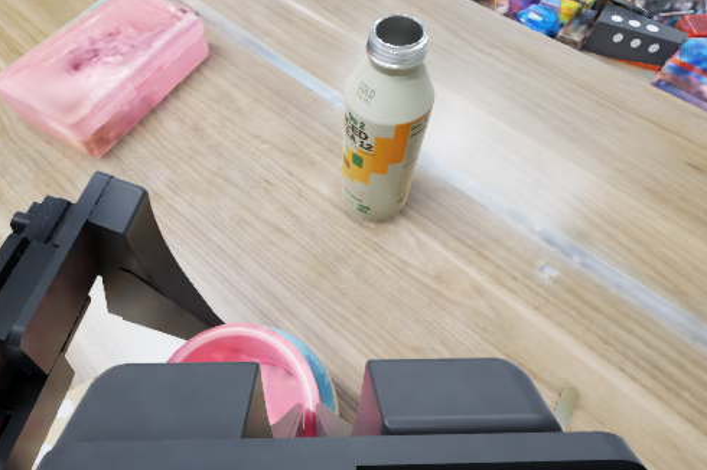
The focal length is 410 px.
Prompt: Compute the real length of the pink box at (129, 58). Use inches.
Response: 8.2 in.

Prompt: will need to grip the bottle at (380, 163), how wide is it
Use inches.
Response: Maybe 2.5 in.

Prompt: Roughly how far is the pink box at (129, 58) from the bottle at (380, 163) in the actual scene (inches)?
Response: Around 12.2 in.

Prompt: Planning a pinch grasp on the pink box at (129, 58): how wide is it (inches)?
Response: Probably around 5.3 in.

